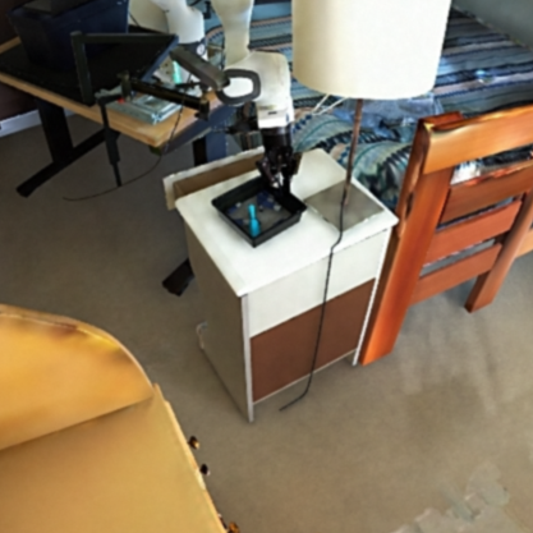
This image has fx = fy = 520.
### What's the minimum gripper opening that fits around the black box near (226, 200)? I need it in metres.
0.171

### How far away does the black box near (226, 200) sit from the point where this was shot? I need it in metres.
1.258

